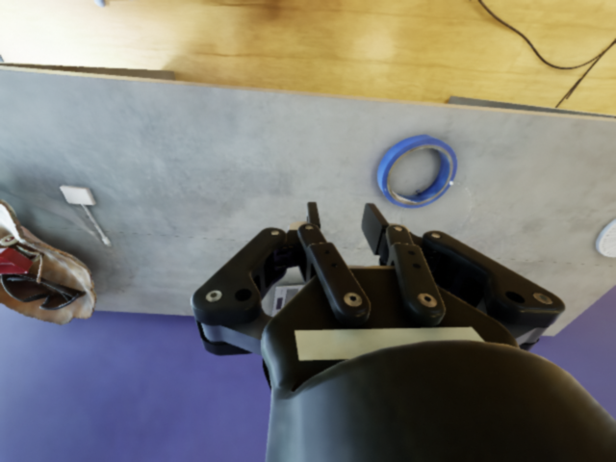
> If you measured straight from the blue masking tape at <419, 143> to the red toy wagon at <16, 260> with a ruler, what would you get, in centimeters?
61 cm
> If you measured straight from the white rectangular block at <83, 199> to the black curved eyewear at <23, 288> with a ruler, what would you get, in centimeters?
24 cm
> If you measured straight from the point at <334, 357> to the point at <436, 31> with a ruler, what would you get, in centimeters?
114 cm
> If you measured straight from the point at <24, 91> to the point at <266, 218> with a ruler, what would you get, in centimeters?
32 cm
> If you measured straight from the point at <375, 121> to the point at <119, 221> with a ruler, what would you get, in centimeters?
42 cm
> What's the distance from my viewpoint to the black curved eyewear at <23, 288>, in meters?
0.41 m
